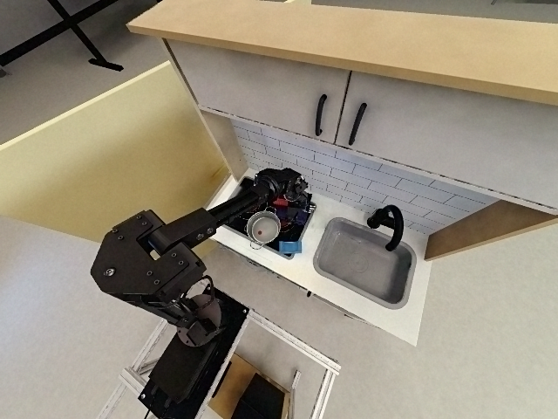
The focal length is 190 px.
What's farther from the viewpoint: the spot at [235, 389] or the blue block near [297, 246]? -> spot at [235, 389]
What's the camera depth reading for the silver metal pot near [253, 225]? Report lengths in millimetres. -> 576
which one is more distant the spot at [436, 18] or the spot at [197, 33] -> spot at [197, 33]
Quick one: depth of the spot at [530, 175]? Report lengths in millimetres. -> 217
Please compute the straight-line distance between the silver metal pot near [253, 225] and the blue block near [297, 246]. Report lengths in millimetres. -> 155
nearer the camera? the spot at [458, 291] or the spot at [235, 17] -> spot at [235, 17]
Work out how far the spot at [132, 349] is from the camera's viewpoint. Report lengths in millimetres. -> 1064
